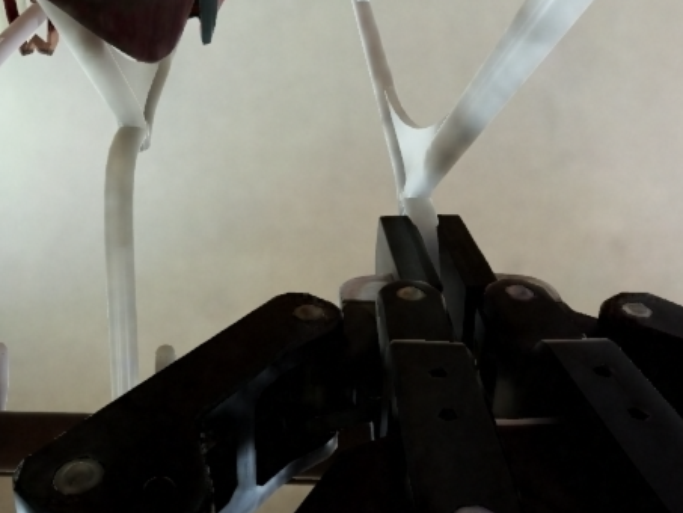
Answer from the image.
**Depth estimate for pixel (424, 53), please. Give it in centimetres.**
184.5 centimetres.

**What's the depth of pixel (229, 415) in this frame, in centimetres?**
10.3 centimetres.

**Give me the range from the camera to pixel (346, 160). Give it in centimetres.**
190.1 centimetres.

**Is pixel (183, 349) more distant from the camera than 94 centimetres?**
Yes.

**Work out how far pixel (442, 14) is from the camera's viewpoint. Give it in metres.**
1.825 metres.

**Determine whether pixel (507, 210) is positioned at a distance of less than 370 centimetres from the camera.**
Yes.

